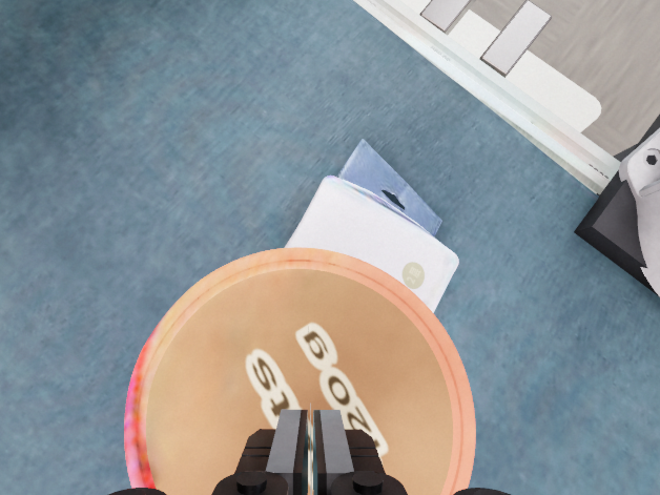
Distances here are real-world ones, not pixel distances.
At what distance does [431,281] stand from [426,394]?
0.14 metres

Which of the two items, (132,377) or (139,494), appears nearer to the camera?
(139,494)

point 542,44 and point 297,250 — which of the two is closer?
point 297,250

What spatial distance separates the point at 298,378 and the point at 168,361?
0.04 meters

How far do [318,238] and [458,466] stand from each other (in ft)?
0.52

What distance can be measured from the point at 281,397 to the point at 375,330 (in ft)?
0.12

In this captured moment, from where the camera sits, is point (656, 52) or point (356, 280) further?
point (656, 52)

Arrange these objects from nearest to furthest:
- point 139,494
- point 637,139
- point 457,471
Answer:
point 139,494, point 457,471, point 637,139

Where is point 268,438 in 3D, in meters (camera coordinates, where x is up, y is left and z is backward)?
(-0.044, 0.014, -0.111)

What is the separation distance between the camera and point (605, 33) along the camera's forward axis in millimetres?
1225

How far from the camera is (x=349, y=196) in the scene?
0.28m

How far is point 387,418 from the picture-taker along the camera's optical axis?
0.470ft

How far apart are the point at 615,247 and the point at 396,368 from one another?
0.958 feet

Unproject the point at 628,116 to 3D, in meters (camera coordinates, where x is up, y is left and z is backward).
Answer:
(0.327, -0.742, -1.197)

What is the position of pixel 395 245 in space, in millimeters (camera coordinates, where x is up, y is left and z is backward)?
(1, -38, -279)

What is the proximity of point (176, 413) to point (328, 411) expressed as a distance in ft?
0.17

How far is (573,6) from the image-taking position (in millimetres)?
1231

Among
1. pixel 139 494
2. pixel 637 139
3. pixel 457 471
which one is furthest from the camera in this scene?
pixel 637 139

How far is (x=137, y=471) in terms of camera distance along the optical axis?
0.461 feet

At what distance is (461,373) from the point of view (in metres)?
0.14

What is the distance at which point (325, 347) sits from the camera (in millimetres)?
145

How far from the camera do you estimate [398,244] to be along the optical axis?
0.916 ft

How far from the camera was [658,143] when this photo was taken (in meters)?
0.37
